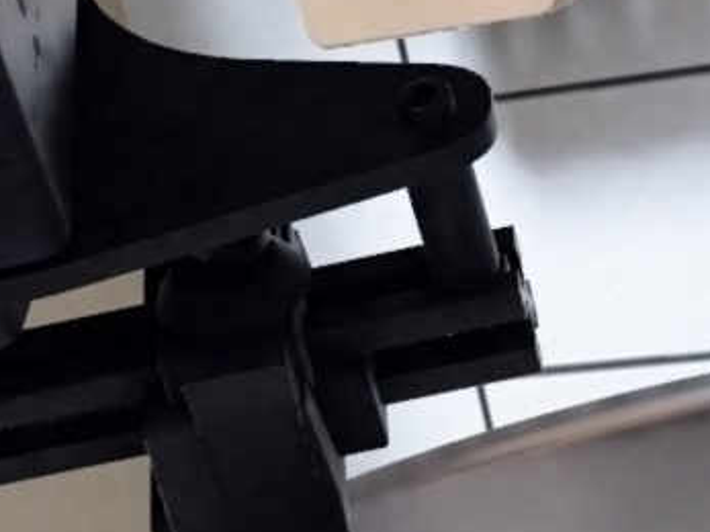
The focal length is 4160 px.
- camera to pixel <471, 273> distance pls
- 361 mm
- Guess how far pixel <222, 232> is from the lens.
- 350 mm
- So how far away from us is pixel <481, 236> in this picture?
- 359 mm
- Could you estimate how far pixel <250, 316> is from the camera?
- 359 mm
- Has pixel <371, 295> got more than 510 mm of space between it and the camera? Reply YES or NO.
- NO
- What's the range from the camera to pixel <199, 209>?
- 350 mm
- How far does pixel <449, 148> lie from the point of view of this shot?
- 349 mm
